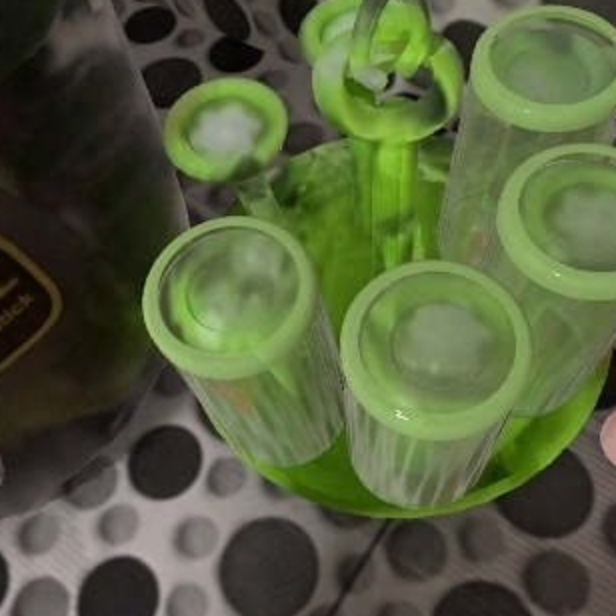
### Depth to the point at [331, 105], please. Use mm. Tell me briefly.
I'd say 181 millimeters.

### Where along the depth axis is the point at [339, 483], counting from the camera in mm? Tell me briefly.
267 millimeters, roughly.

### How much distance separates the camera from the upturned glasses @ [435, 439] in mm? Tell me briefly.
Around 159 millimeters.

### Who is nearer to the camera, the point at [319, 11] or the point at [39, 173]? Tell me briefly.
That's the point at [39, 173].

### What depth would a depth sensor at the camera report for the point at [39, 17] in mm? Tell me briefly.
Around 155 millimeters.

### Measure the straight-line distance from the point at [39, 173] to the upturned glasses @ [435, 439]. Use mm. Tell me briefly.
Just about 127 millimeters.

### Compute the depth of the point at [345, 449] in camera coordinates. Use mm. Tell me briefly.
Roughly 280 millimeters from the viewpoint.

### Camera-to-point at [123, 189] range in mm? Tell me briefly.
I'd estimate 214 millimeters.

